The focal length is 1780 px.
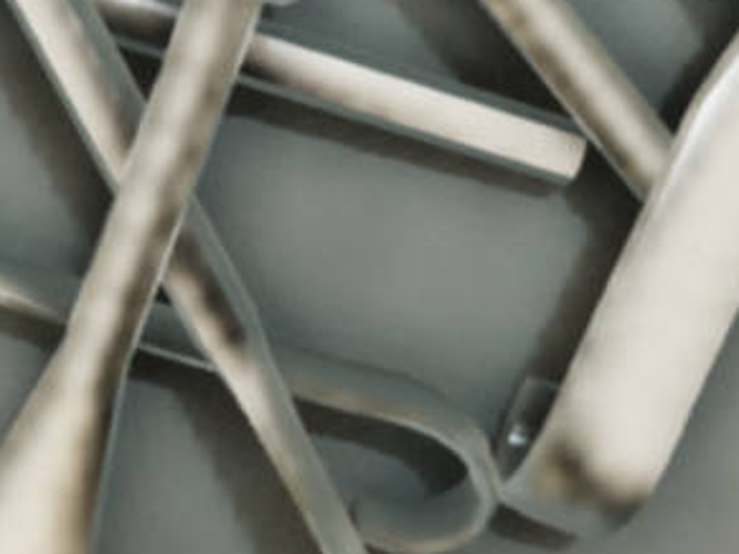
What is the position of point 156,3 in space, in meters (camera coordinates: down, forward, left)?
(-0.021, 0.134, 0.016)

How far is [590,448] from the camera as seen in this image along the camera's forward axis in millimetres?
140

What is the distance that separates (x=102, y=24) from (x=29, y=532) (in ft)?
0.128

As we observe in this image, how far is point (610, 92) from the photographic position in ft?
0.444

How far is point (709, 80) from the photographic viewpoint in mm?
136

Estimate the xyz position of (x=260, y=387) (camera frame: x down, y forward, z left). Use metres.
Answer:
(0.008, 0.136, 0.008)

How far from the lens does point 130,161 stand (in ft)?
0.416

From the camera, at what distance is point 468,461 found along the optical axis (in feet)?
0.470

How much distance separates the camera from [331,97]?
0.138 meters

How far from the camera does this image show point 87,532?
5.39 inches

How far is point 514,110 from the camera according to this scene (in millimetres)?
141

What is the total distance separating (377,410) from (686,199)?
29 mm

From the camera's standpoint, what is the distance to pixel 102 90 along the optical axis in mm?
129

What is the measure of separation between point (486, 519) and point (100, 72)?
4.7 cm

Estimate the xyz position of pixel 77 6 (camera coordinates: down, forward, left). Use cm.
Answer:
(-1.9, 12.8, 2.1)

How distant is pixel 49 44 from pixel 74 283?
0.023 meters
